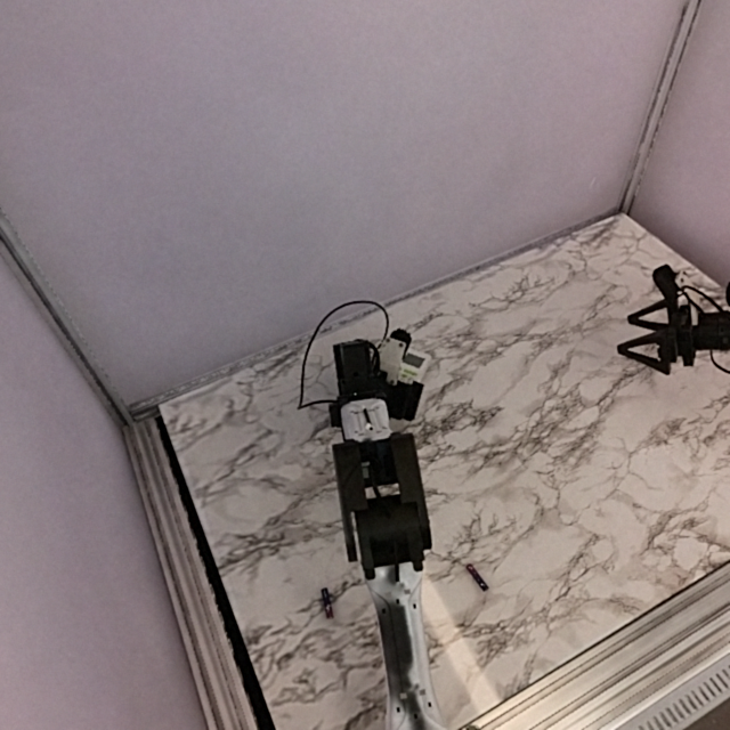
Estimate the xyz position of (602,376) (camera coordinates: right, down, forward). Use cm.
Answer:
(43.5, 2.2, 111.2)

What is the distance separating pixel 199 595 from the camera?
945 mm

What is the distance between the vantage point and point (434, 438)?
1051mm

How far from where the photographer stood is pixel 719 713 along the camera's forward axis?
770mm

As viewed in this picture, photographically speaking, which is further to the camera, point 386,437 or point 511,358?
point 511,358

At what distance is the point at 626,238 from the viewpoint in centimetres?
134.7

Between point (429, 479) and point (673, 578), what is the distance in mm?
381

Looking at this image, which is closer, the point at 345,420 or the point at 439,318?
the point at 345,420

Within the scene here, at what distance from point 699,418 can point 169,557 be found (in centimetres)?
92.5

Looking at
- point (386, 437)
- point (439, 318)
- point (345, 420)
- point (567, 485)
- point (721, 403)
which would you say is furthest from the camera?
point (439, 318)

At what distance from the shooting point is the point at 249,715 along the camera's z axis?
0.836 metres

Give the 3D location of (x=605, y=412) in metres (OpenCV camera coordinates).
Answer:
(0.420, 0.083, 1.064)

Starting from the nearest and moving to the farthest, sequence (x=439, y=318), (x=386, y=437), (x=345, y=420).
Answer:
(x=386, y=437) < (x=345, y=420) < (x=439, y=318)

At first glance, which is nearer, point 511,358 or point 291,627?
point 291,627

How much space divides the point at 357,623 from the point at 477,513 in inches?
9.78

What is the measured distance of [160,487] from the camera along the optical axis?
1.070 m

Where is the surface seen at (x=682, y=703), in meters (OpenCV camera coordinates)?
(0.407, 0.433, 0.779)

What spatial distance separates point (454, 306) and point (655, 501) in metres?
0.522

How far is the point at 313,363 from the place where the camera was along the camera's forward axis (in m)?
1.176

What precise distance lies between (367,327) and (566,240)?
0.506 m

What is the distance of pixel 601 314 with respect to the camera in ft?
3.970

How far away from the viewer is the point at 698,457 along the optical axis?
0.997 metres

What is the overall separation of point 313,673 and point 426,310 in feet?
2.307
